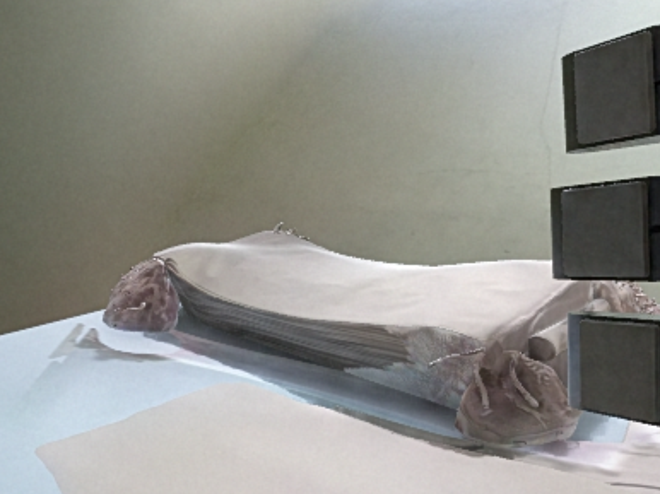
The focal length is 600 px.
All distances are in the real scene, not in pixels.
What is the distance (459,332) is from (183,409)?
15.2 cm

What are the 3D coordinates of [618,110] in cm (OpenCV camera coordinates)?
(7.5, -3.7, 18.4)

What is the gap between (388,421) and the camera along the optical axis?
33.9 cm

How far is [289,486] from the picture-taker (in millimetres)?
252

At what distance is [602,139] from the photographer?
188mm

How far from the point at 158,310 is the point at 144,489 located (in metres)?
0.23

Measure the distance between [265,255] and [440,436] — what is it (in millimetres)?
242

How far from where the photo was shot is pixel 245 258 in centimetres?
49.5

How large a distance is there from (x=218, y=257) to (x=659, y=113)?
1.167 ft

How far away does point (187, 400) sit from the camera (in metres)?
0.34

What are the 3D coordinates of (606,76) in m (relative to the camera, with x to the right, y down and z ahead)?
(0.073, -0.047, 0.186)

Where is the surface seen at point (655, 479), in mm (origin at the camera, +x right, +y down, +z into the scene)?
(139, 104, 298)

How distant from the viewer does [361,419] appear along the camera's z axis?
33.7 cm

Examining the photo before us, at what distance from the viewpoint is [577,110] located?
0.632ft

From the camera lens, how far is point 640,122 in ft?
0.59

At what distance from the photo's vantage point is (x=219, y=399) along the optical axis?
34.6 centimetres
